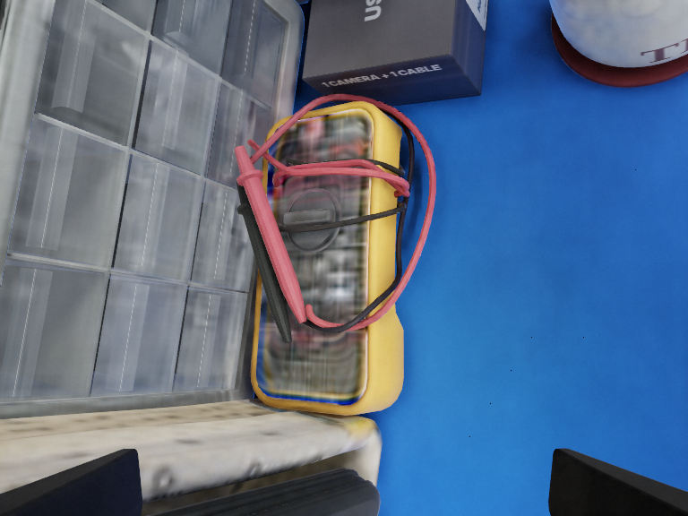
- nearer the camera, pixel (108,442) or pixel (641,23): pixel (108,442)
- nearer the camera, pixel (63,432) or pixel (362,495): pixel (63,432)
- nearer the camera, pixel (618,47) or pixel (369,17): pixel (618,47)
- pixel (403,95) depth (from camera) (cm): 32.7
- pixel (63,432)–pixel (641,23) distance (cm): 28.1
